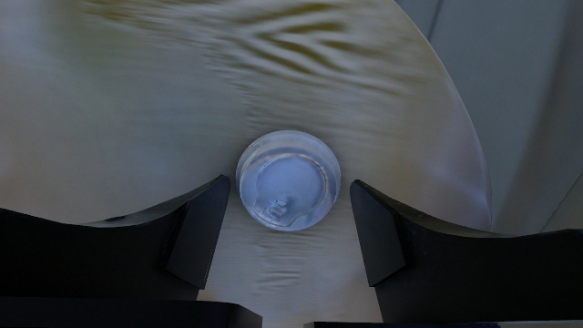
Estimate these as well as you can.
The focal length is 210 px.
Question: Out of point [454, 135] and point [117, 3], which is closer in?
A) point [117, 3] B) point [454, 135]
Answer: A) point [117, 3]

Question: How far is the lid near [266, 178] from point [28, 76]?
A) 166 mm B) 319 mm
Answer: A) 166 mm

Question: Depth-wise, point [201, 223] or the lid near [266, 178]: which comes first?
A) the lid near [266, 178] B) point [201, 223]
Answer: B) point [201, 223]

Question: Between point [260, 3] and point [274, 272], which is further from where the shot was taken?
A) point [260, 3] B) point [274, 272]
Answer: B) point [274, 272]

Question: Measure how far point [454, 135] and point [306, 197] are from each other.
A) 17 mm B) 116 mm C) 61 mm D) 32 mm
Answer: B) 116 mm

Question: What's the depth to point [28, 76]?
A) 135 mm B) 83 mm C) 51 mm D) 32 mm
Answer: A) 135 mm

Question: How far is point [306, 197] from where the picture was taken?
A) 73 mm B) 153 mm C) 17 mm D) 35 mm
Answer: B) 153 mm

